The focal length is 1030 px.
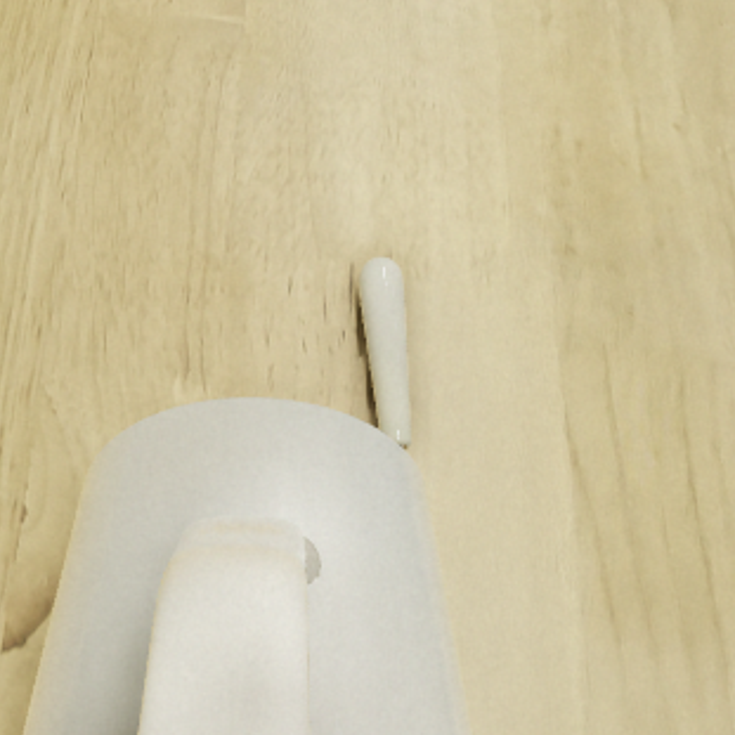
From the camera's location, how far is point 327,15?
37.2cm

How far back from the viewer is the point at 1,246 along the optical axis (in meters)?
0.310

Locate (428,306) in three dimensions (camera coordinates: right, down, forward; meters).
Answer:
(0.018, -0.018, 0.321)

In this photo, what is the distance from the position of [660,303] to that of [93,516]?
0.215 meters

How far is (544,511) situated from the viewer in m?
0.295

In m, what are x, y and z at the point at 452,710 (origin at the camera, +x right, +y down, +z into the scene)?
(0.013, 0.052, 0.157)

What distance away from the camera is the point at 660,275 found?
1.110ft

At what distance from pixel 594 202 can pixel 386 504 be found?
20.2cm

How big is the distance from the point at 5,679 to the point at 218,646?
0.174 meters

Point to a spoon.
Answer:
(379, 284)

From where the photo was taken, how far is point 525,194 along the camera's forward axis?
1.136ft

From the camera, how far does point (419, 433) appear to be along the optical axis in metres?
0.300

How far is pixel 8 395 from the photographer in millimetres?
287

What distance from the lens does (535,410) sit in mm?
309

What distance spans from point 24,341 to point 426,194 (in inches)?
5.35
